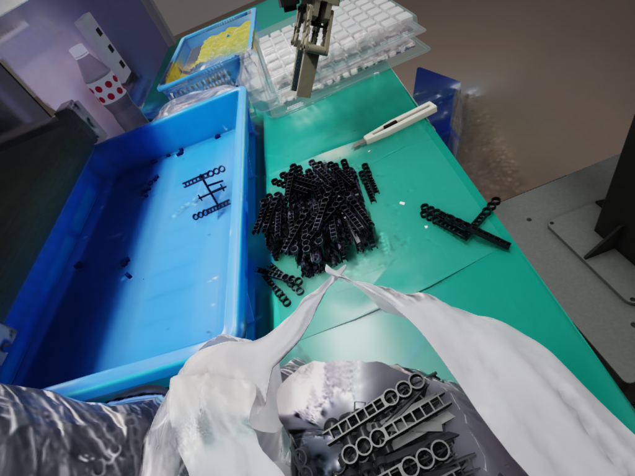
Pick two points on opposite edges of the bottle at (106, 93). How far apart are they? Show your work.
Physical span ≈ 6.2 cm
Edges: (98, 100), (121, 83)
Apparent span = √((121 - 98)² + (100 - 83)²) = 29 px
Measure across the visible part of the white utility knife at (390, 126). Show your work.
Physical span ≈ 14.2 cm
Edges: (352, 146), (435, 105)
Apparent span = √((435 - 352)² + (146 - 105)²) = 93 px
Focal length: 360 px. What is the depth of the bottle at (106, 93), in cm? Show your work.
Depth = focal length × physical span / apparent span = 360 × 6.2 / 29 = 77.0 cm
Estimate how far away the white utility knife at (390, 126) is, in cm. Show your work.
Depth = focal length × physical span / apparent span = 360 × 14.2 / 93 = 55.0 cm
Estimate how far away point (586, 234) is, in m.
0.84
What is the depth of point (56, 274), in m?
0.59
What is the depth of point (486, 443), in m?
0.20
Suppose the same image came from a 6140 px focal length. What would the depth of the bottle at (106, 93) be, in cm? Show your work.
Depth = focal length × physical span / apparent span = 6140 × 6.2 / 29 = 1312.7 cm
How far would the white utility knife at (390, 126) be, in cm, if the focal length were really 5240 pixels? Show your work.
Depth = focal length × physical span / apparent span = 5240 × 14.2 / 93 = 800.1 cm
